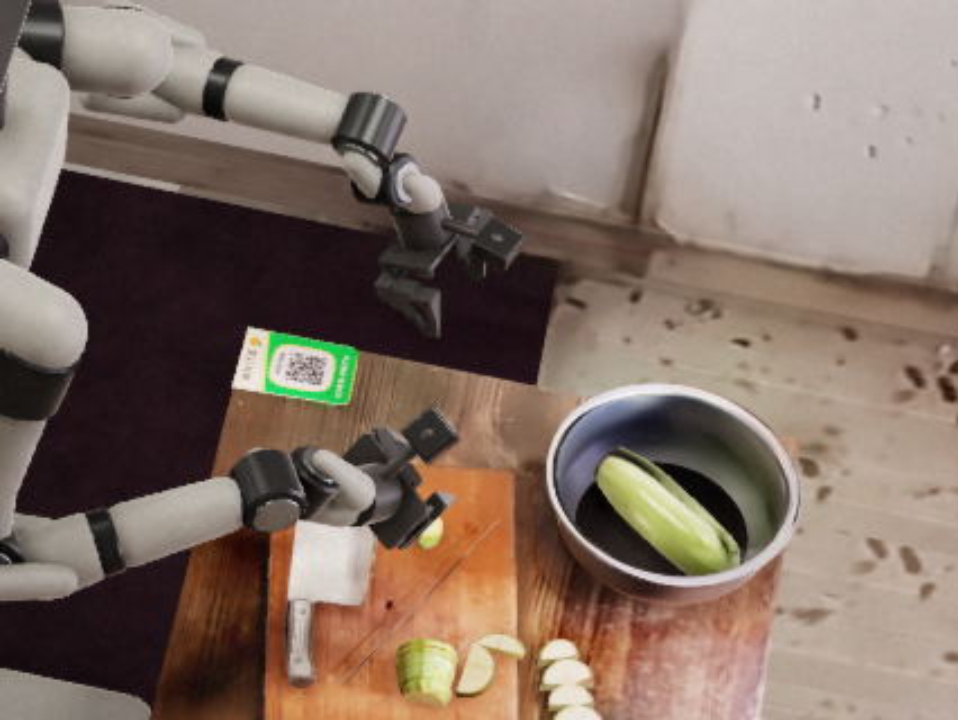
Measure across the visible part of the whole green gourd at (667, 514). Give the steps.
Actual span: about 6.3 cm
Opposite edges: (645, 537), (687, 495)
Apparent span = sqrt((687 - 645)^2 + (537 - 495)^2) = 59 px
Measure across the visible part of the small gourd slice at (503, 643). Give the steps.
Actual span: about 4.7 cm
Opposite edges: (479, 637), (523, 649)
Apparent span = sqrt((523 - 479)^2 + (649 - 637)^2) = 46 px
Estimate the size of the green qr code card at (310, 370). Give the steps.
Actual span: about 12.3 cm
Opposite edges: (241, 357), (354, 379)
Apparent span = sqrt((354 - 241)^2 + (379 - 357)^2) = 115 px
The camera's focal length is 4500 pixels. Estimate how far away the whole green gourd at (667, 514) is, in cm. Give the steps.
Depth = focal length * actual span / apparent span = 4500 * 6.3 / 59 = 480.5 cm
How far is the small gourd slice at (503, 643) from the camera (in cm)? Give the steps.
Depth = focal length * actual span / apparent span = 4500 * 4.7 / 46 = 459.8 cm
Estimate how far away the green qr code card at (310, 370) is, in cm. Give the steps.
Depth = focal length * actual span / apparent span = 4500 * 12.3 / 115 = 481.3 cm
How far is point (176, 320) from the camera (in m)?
5.782
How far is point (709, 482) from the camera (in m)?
4.781
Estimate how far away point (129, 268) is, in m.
5.828
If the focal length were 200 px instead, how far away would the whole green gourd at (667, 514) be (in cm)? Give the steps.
Depth = focal length * actual span / apparent span = 200 * 6.3 / 59 = 21.4 cm
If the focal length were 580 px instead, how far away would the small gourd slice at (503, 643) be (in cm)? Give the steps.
Depth = focal length * actual span / apparent span = 580 * 4.7 / 46 = 59.3 cm
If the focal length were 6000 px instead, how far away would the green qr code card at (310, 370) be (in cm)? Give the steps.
Depth = focal length * actual span / apparent span = 6000 * 12.3 / 115 = 641.7 cm
